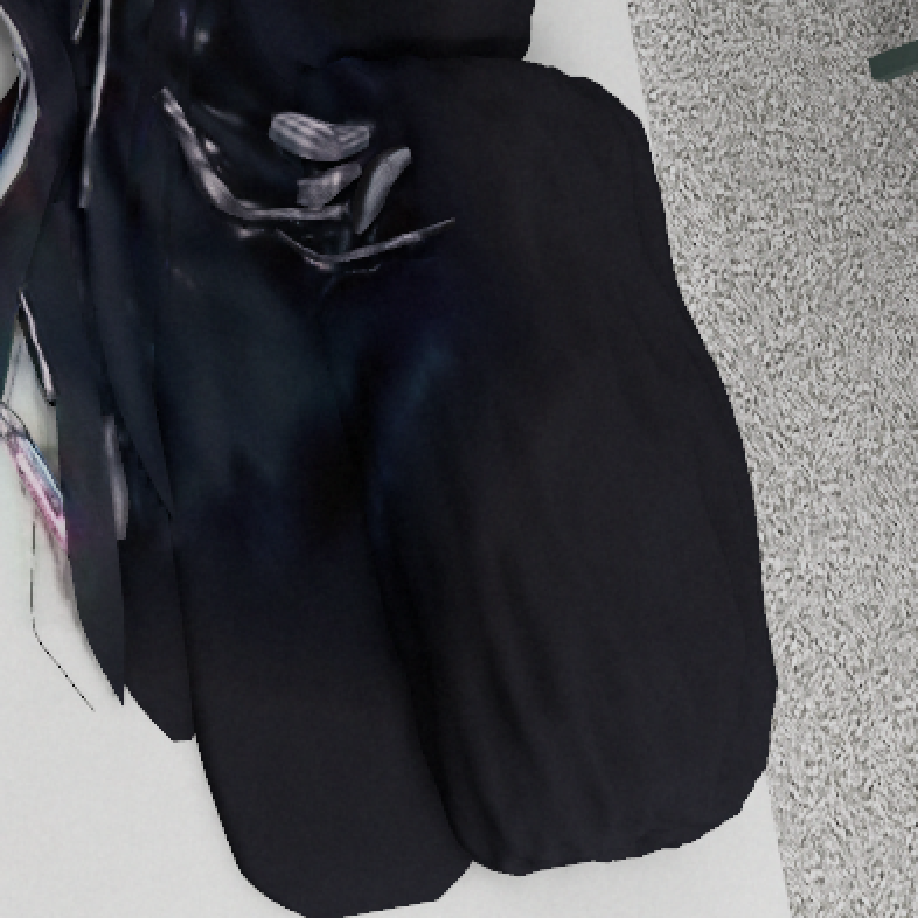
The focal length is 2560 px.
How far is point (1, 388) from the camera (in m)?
2.194
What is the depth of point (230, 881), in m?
2.209
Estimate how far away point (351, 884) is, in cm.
227.0
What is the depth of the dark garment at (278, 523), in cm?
232.6
